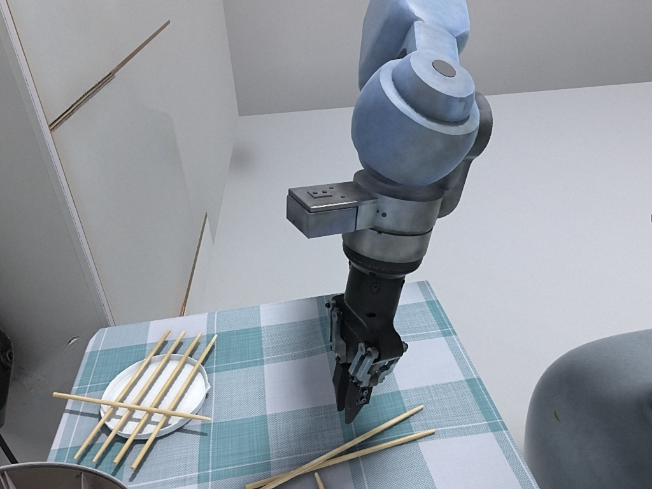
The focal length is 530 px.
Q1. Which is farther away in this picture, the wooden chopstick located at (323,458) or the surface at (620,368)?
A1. the surface at (620,368)

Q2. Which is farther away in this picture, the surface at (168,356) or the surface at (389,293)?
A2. the surface at (168,356)

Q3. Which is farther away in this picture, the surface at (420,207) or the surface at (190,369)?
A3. the surface at (190,369)

